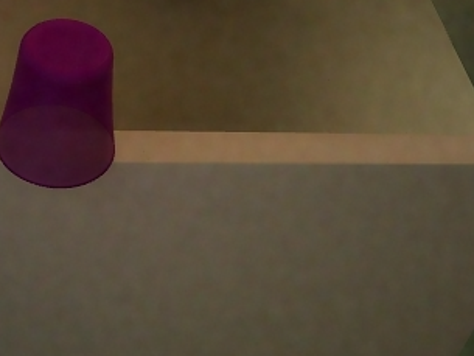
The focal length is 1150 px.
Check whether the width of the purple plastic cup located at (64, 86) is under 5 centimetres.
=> No.
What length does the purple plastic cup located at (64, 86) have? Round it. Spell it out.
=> Ten centimetres.
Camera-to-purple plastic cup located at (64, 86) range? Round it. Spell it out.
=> Sixty-six centimetres.
